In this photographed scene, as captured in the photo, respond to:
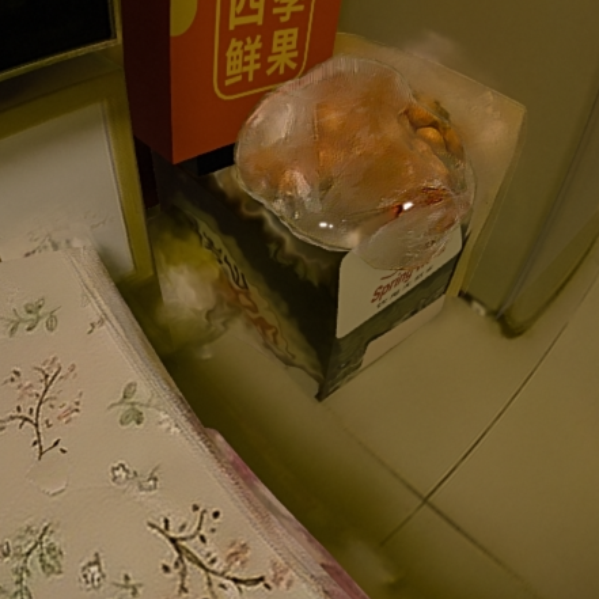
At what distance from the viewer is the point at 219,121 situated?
1.492 ft

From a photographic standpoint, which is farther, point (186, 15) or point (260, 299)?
point (260, 299)

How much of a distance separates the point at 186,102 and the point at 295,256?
0.594 ft

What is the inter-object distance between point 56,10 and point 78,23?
1.4 cm

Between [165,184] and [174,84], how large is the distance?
19.5 centimetres

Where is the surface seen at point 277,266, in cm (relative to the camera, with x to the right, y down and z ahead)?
(-2.0, -3.0, 43.4)

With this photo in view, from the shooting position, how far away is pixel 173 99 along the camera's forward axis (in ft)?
1.300

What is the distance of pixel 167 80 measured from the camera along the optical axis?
0.384 metres

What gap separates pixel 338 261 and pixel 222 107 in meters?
0.198

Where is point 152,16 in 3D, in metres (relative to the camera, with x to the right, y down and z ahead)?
(-0.133, -0.252, 0.353)

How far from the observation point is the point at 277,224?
0.443 meters

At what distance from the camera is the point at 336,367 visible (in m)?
0.498

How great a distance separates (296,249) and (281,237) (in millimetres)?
20

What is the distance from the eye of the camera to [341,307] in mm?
391

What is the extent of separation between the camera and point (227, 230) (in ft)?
1.565

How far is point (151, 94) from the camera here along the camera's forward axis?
1.377 ft

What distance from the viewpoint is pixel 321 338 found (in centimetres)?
45.1

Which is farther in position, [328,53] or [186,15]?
[328,53]

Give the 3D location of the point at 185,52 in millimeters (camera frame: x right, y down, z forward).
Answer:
(-103, -219, 369)

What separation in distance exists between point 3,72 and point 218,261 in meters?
0.380
